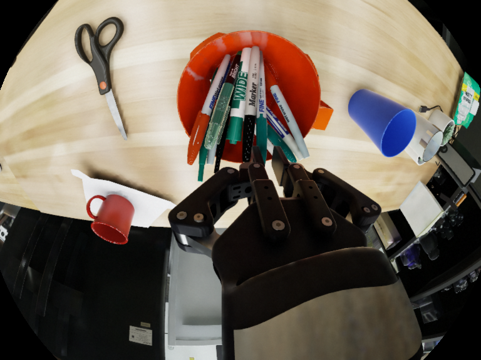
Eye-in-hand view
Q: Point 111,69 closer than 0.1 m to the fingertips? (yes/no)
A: No
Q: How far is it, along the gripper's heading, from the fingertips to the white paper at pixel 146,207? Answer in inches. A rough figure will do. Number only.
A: 4
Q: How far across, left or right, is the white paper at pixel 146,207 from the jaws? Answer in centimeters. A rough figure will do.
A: left by 23
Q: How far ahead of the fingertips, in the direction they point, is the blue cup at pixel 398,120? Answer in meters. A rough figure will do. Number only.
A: 0.04
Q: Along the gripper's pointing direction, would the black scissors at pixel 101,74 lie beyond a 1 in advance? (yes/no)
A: Yes
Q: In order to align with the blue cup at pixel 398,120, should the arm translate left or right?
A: right
